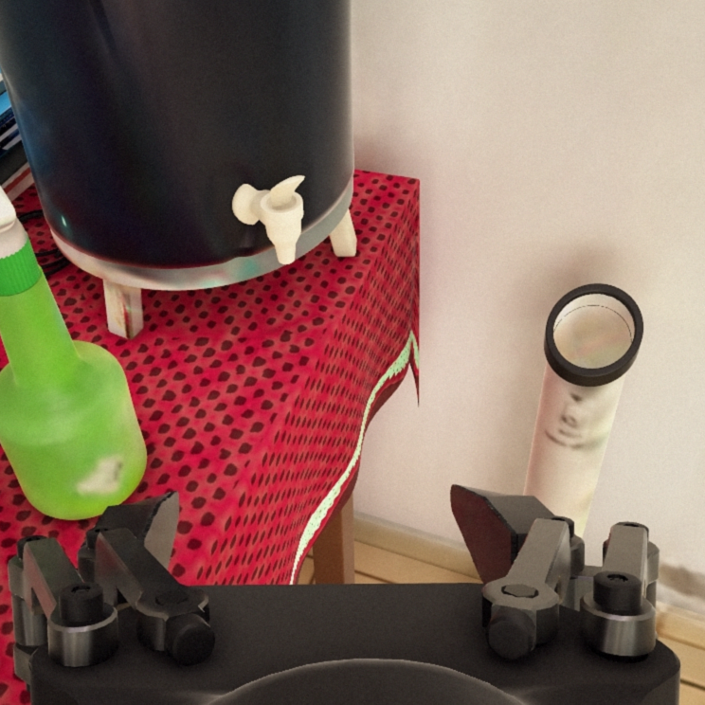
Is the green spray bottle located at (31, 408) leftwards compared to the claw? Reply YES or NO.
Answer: YES
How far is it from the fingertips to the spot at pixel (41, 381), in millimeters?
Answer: approx. 257 millimeters
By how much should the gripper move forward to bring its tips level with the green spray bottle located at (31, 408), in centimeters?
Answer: approx. 22.1 centimeters
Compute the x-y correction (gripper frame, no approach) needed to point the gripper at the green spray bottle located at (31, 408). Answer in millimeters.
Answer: left 149 millimeters and down 18 millimeters
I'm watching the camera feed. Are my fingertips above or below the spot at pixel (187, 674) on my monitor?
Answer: above
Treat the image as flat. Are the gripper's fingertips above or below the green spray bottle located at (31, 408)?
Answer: below
